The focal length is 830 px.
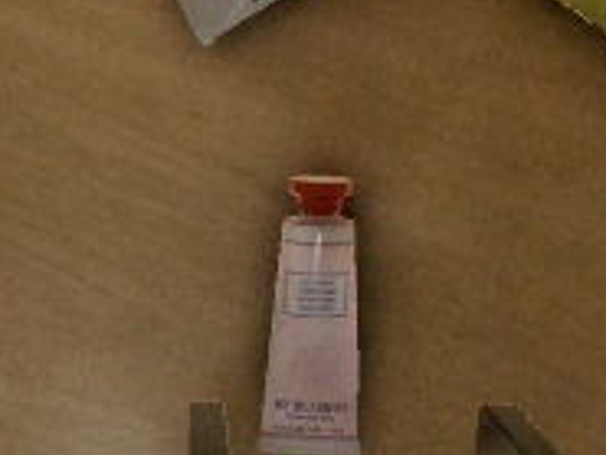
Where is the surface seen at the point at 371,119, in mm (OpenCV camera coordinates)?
(19, -30, 240)

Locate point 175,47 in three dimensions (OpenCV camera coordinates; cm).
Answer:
(-3.6, -5.0, 23.1)

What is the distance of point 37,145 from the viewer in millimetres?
228

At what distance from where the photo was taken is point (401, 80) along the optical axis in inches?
9.44

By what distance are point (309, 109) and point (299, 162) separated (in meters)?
0.015

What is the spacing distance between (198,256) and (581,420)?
12.4cm

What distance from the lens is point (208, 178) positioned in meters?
0.235

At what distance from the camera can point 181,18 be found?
0.758 ft

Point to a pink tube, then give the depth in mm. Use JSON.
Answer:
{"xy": [309, 279], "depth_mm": 224}

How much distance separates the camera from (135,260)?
0.234m

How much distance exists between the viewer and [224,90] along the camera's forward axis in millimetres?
234

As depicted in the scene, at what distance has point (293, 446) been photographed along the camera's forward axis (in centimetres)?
24.0

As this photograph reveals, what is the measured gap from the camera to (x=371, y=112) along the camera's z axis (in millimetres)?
239

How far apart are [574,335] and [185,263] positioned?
11.6 centimetres

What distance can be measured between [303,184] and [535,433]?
93 mm
